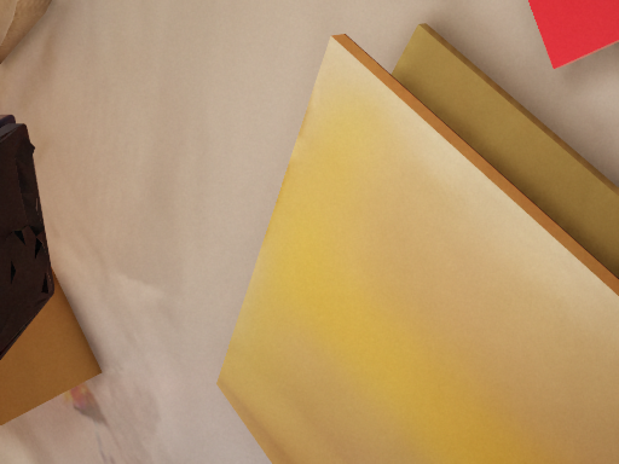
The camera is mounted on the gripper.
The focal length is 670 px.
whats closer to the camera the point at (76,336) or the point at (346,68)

The point at (346,68)

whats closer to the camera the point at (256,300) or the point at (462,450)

The point at (462,450)

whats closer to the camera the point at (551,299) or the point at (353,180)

The point at (551,299)

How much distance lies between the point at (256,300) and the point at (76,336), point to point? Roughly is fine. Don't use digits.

Nine inches

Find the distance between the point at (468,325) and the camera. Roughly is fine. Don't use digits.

Eight inches

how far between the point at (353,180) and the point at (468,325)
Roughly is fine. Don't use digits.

Two inches

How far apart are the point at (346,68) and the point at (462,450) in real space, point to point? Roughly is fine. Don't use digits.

Five inches

